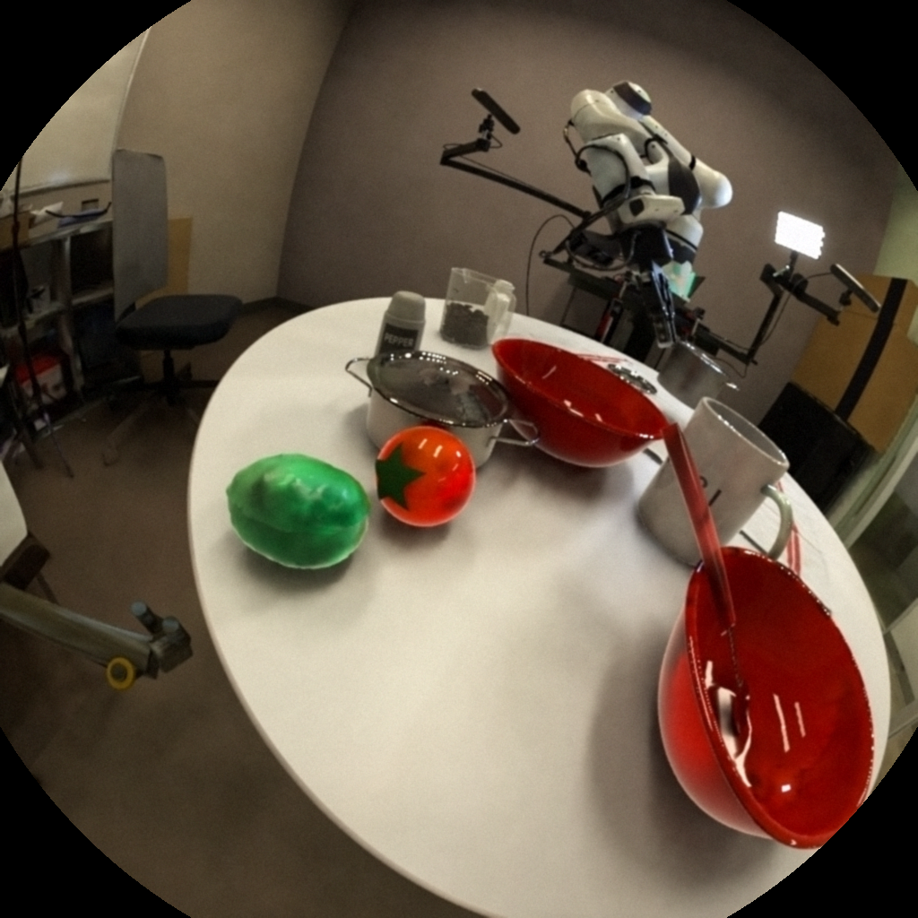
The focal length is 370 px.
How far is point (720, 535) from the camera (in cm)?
20.1
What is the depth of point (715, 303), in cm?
157.4
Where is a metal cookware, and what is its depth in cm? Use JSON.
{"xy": [482, 396], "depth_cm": 23.6}
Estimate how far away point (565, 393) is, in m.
0.35
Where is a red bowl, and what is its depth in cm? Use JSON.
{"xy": [534, 391], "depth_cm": 22.8}
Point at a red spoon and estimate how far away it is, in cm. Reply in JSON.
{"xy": [720, 579], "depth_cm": 12.3}
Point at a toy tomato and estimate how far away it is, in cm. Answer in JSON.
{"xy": [414, 491], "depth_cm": 15.6}
